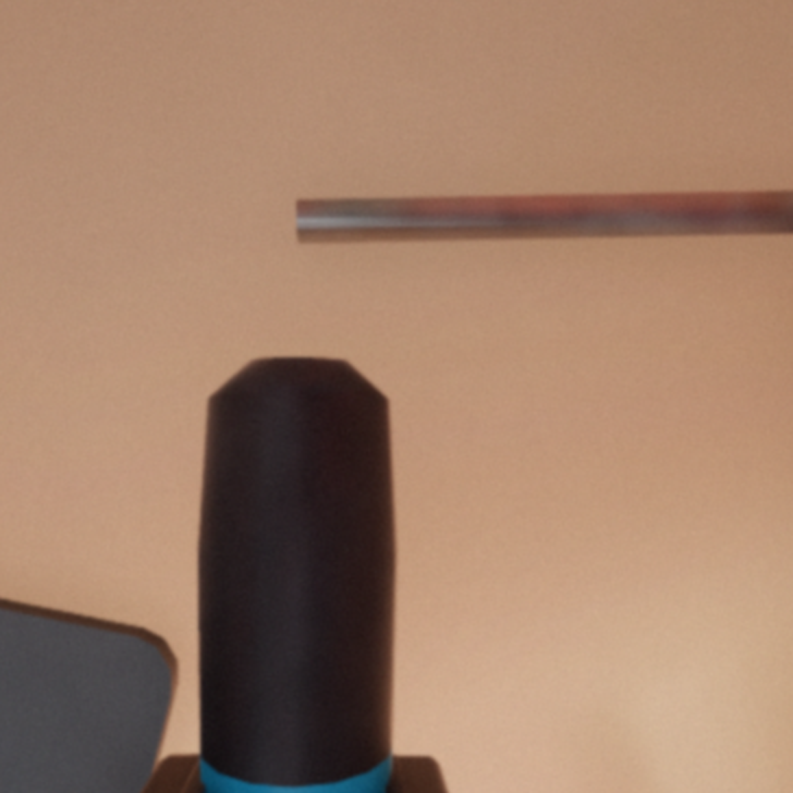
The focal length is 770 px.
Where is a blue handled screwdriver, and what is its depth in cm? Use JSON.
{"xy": [277, 563], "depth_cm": 7.1}
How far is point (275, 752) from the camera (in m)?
0.071
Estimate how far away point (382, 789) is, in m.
0.076
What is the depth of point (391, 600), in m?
0.077
